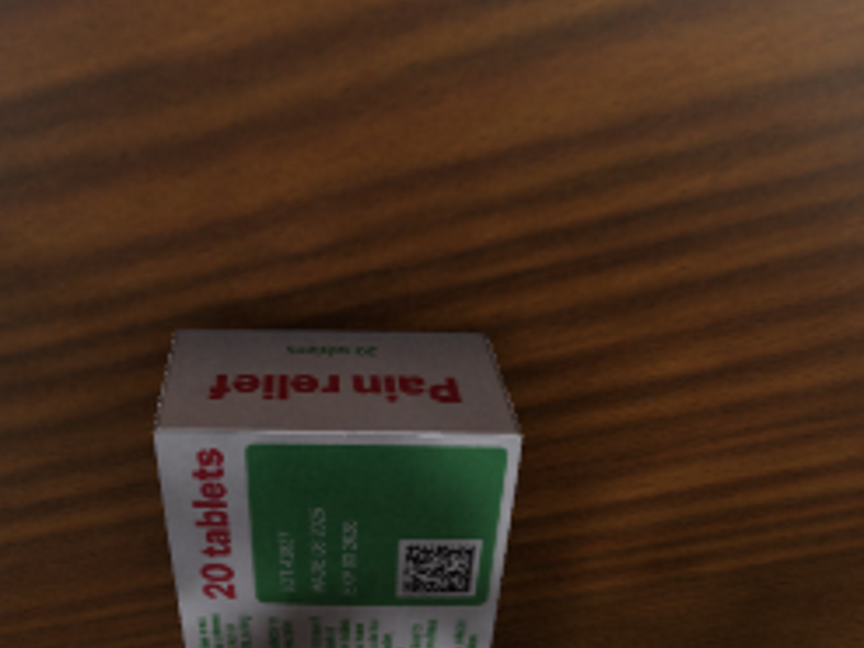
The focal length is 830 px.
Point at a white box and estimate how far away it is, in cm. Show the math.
Position in the image: (334, 506)
Opposite edges: (178, 602), (496, 602)
Apparent span = 496 - 178 = 318 px
Physical span ≈ 4.9 cm
Depth = focal length · physical span / apparent span = 830 · 4.9 / 318 = 12.8 cm
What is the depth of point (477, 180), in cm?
11.9
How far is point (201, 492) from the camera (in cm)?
11.6
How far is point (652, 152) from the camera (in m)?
0.12
